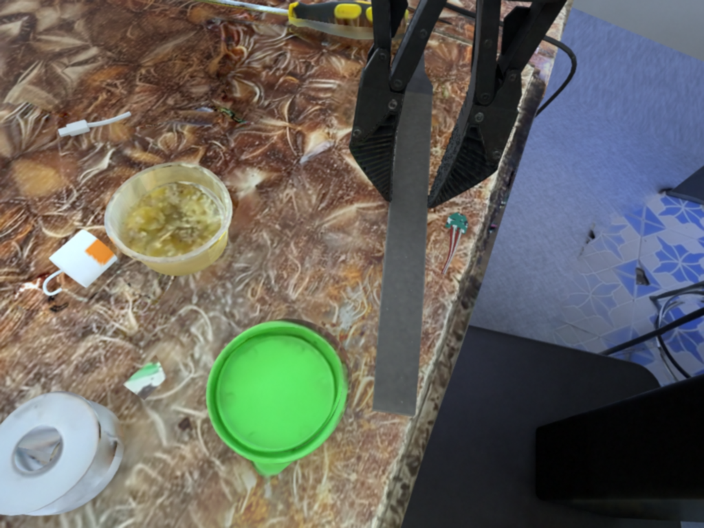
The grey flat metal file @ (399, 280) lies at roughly 0.256 m from the camera.
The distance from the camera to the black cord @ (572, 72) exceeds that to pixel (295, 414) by 0.227 m.
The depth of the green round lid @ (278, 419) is 0.237 m.
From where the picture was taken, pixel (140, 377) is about 0.244 m away.
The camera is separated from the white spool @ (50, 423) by 0.203 m.
